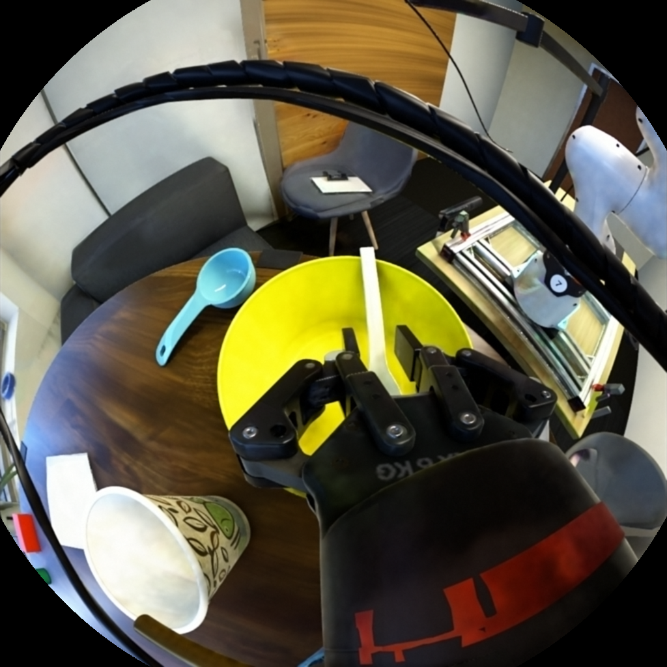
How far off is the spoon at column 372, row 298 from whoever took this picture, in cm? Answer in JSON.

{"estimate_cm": 19}

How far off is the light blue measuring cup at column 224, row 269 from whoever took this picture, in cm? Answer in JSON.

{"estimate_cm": 26}

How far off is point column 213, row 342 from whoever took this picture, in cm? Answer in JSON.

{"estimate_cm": 24}

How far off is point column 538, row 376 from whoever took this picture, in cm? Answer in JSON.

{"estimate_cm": 44}

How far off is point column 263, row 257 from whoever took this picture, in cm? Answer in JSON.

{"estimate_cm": 29}

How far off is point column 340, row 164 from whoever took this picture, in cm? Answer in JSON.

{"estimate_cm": 142}

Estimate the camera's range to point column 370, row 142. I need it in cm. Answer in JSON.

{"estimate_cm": 133}

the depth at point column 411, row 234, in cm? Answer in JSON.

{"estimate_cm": 177}

